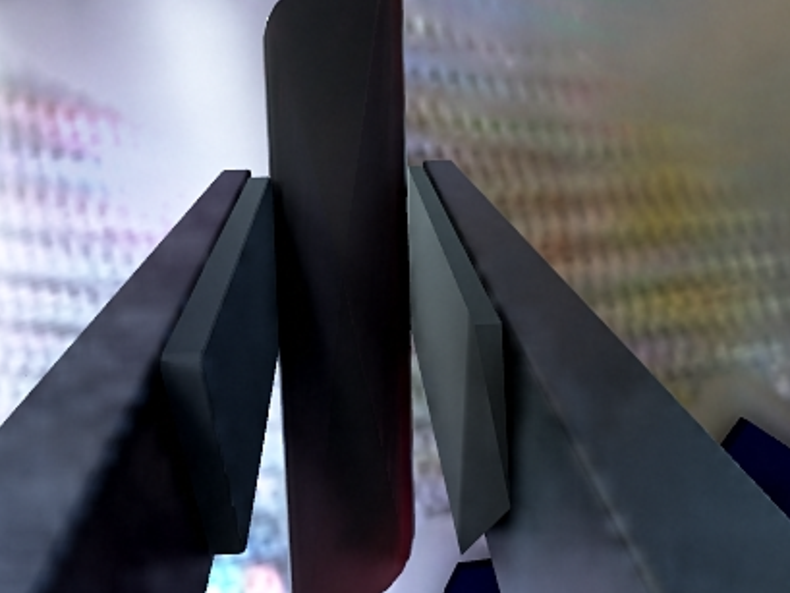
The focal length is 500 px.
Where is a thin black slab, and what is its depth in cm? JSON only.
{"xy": [337, 412], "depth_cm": 6.9}
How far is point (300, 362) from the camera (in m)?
0.07
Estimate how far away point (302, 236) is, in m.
0.07
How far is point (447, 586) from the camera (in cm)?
11.6
